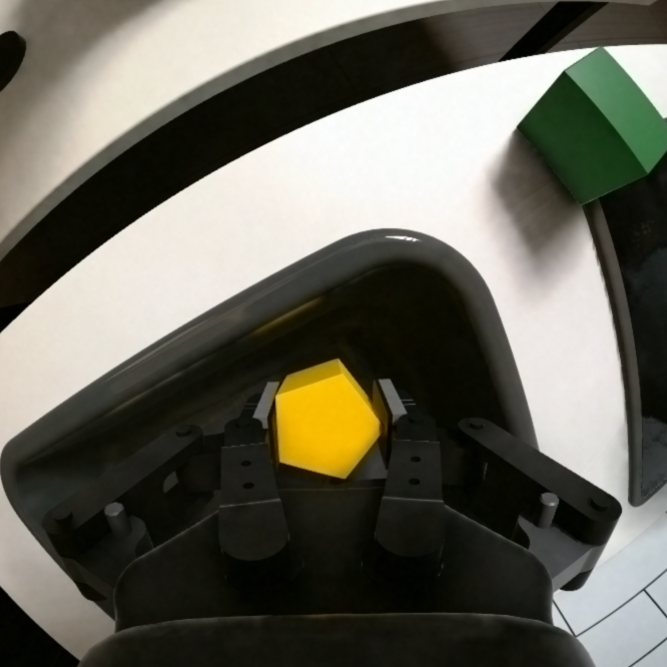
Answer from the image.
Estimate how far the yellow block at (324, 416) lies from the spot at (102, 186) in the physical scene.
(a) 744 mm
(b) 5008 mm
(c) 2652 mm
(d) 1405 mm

(a) 744 mm

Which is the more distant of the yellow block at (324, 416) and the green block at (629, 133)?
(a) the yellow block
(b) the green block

(a) the yellow block

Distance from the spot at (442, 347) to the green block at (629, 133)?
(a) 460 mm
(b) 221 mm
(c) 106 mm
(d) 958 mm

(c) 106 mm

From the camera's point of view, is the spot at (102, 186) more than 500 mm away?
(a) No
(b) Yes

(b) Yes

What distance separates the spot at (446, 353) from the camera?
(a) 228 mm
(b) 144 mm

(b) 144 mm

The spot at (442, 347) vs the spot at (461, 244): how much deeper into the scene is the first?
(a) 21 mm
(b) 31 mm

(b) 31 mm

